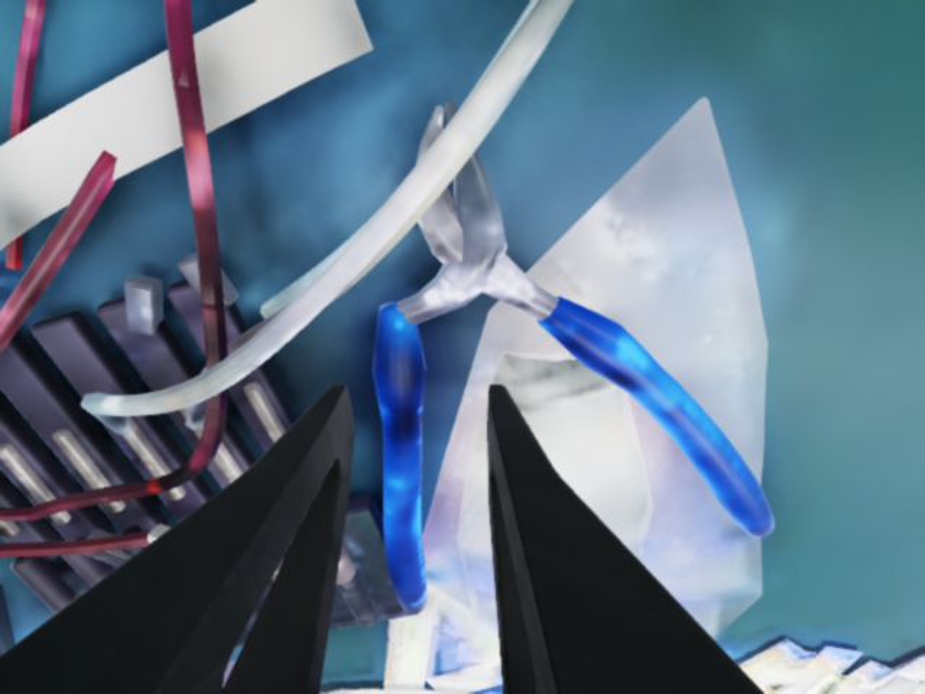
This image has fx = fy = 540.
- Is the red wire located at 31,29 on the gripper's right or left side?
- left
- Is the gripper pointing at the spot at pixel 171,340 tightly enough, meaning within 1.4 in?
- No.
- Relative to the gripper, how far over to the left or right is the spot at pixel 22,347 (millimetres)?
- Around 88 mm to the left.
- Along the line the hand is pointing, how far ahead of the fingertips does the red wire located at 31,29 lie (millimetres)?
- Around 24 mm forward.
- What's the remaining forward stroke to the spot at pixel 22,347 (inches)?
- The spot at pixel 22,347 is 0.4 in ahead.
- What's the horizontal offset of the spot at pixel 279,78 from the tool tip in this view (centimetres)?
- Around 2.1 cm to the left.
